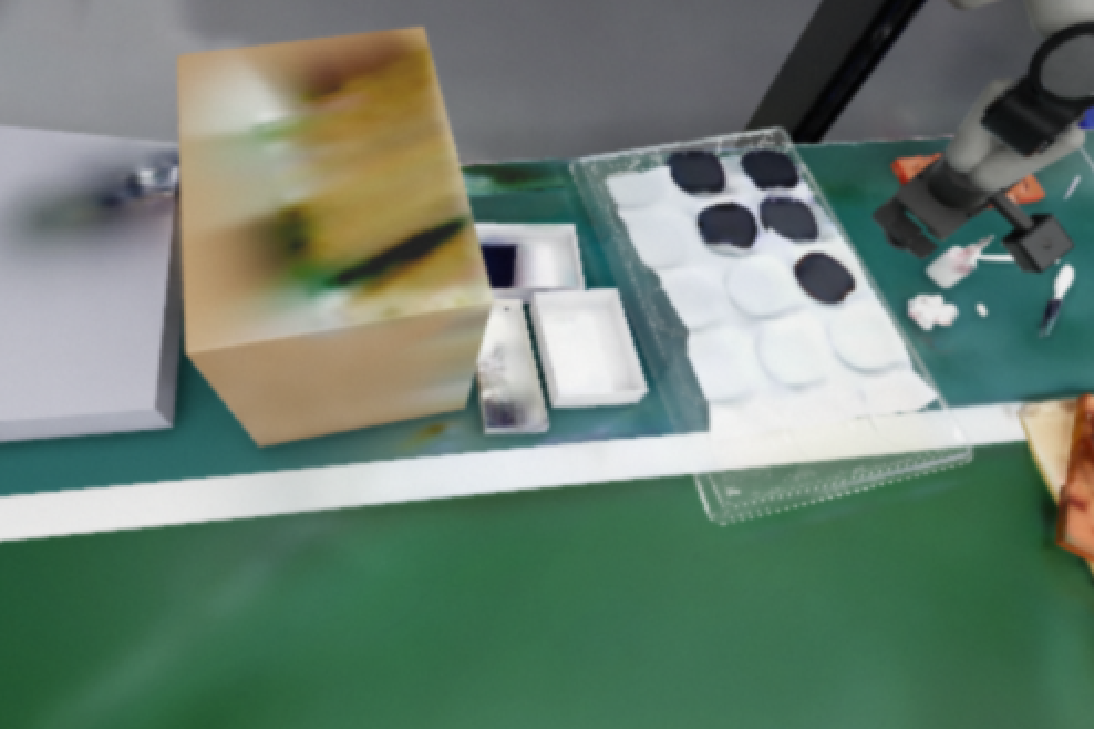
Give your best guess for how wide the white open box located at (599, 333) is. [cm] 11.4 cm
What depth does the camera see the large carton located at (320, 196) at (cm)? 57.6 cm
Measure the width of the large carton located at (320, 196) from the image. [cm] 23.4 cm
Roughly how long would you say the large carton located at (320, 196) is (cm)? 39.2 cm
